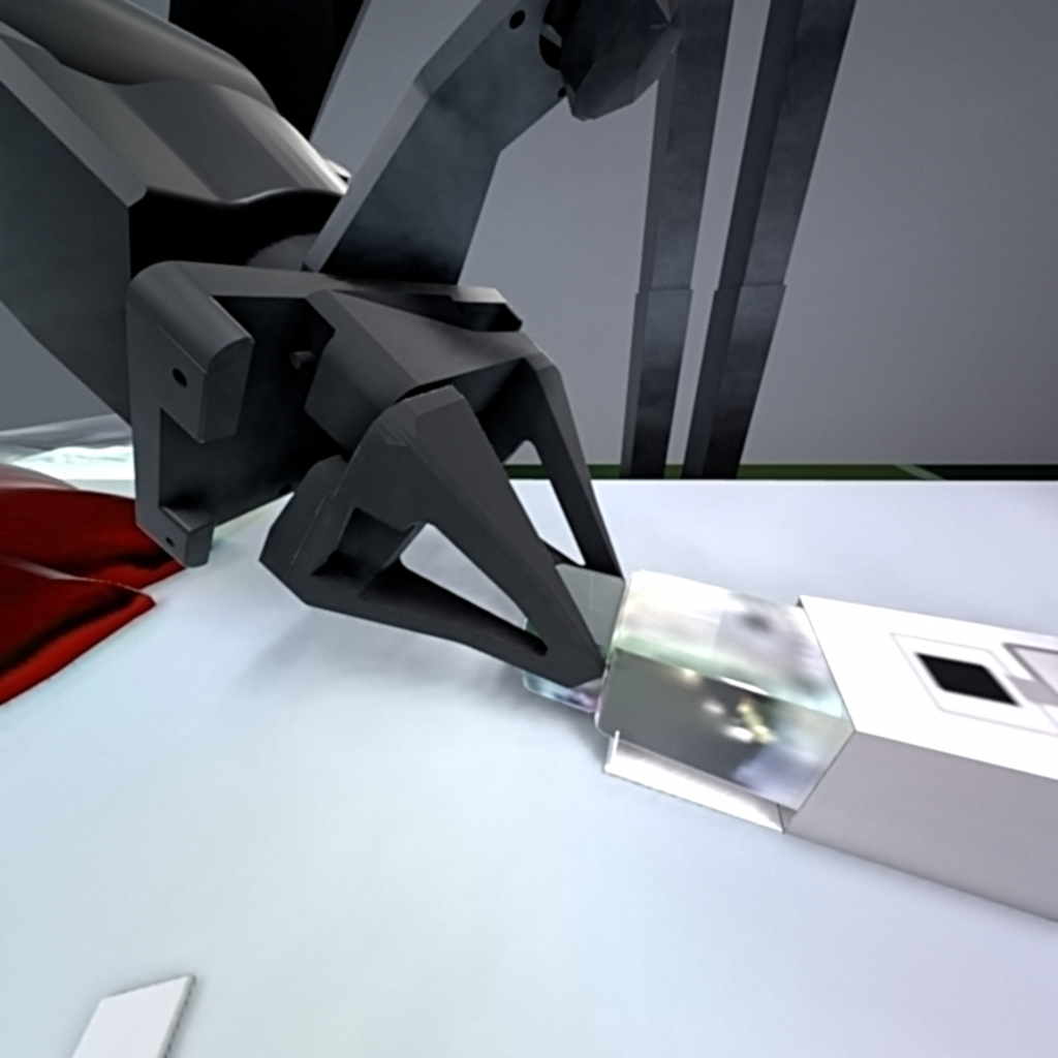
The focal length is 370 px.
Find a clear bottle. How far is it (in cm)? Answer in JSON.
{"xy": [786, 712], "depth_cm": 7.9}
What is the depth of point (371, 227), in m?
0.067
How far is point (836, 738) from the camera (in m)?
0.077
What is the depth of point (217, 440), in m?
0.070
